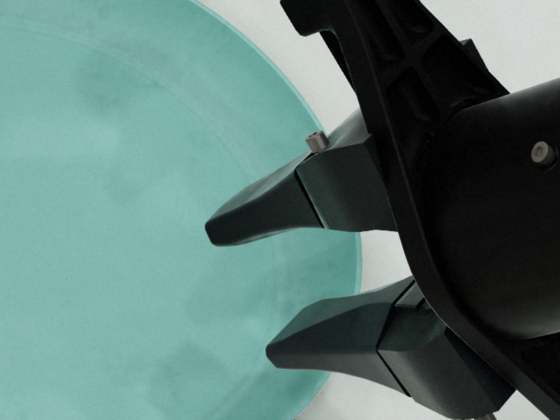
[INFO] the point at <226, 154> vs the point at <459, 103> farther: The point at <226, 154>
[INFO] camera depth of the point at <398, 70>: 50.8 centimeters
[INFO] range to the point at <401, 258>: 71.3 centimeters
